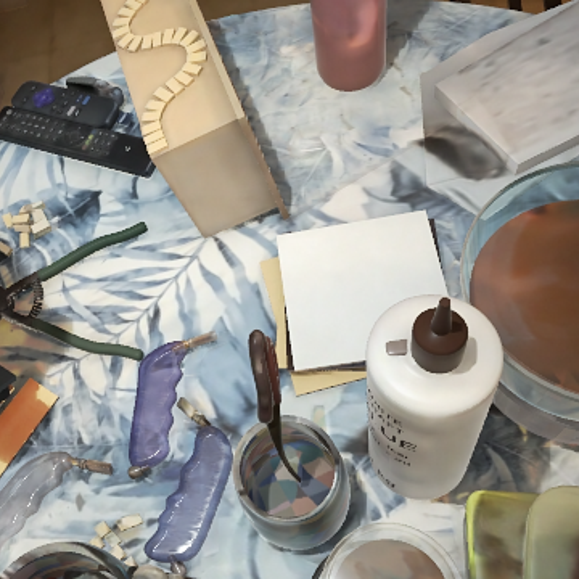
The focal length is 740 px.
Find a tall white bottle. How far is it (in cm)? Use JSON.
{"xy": [435, 436], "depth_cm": 47.0}
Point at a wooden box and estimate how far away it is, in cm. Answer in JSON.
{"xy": [201, 95], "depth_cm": 67.8}
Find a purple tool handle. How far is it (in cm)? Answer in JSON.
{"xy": [187, 528], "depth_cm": 62.9}
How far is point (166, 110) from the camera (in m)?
0.684
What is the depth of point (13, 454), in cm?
70.8
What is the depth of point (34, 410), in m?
0.726
